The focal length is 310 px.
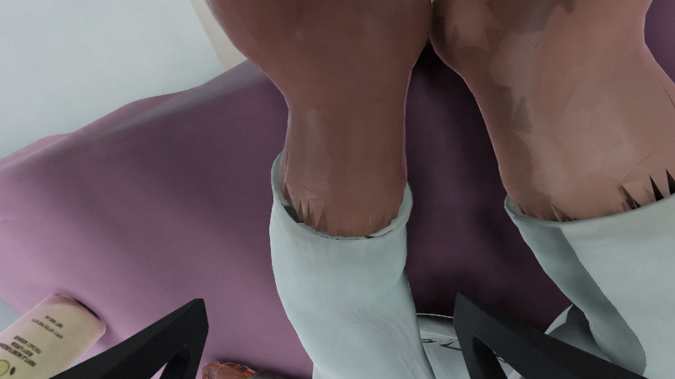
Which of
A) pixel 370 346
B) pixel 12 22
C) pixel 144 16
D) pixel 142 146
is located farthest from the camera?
pixel 144 16

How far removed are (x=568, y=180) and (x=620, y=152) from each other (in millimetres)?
11

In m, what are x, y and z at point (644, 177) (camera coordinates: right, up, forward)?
(0.065, 0.003, 0.065)

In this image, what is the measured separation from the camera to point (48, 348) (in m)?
0.342

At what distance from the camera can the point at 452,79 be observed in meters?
0.109

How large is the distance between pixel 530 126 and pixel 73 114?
0.798m

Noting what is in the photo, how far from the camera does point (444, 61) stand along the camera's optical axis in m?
0.089

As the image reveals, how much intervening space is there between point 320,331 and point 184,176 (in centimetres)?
12.2

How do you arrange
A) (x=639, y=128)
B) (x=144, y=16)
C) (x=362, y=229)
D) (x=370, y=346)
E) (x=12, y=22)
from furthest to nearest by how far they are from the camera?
(x=144, y=16) → (x=12, y=22) → (x=370, y=346) → (x=362, y=229) → (x=639, y=128)

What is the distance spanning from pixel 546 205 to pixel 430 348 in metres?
0.110

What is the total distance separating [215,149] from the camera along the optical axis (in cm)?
16.6

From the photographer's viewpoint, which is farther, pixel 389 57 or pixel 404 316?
pixel 404 316

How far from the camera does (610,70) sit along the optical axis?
6.4 cm

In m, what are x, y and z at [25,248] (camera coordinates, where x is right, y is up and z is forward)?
(-0.343, -0.064, 0.343)

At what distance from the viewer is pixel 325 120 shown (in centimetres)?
8.2

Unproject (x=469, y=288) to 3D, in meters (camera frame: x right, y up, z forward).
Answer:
(0.069, -0.052, 0.162)

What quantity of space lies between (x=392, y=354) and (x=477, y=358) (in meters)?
0.043

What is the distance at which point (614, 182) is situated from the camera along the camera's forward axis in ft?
0.219

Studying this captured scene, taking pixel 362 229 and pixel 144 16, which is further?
pixel 144 16

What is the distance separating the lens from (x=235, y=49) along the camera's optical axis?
939 mm

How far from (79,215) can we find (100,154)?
3.57 inches

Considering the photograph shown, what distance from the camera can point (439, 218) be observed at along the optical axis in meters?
0.144

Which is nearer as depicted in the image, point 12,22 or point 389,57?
point 389,57
